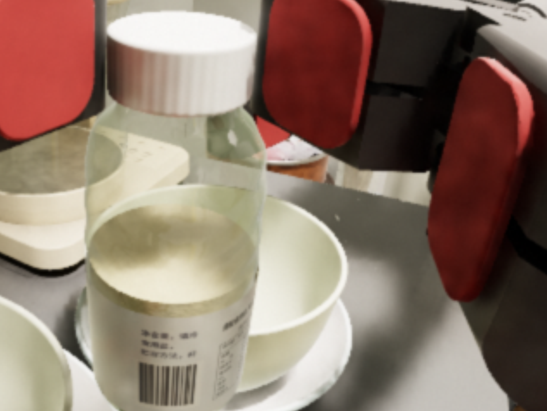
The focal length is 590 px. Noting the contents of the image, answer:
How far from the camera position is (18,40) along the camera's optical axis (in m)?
0.106

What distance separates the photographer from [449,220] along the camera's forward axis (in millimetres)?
92

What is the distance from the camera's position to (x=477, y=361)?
39.9 centimetres

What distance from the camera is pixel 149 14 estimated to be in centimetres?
14.9

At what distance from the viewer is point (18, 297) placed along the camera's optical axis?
0.386 metres

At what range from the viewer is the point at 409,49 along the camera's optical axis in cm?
11.8

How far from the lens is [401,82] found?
0.121 metres

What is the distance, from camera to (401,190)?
0.795m

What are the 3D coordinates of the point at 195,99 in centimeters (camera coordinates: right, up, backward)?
(-1.7, 2.4, -13.2)

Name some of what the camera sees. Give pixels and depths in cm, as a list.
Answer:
- clear bottle (152,337): 15.8 cm
- cream kitchen appliance (57,251): 39.9 cm

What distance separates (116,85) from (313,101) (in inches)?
1.83

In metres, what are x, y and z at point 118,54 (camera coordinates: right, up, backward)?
(-0.035, 0.035, -0.130)
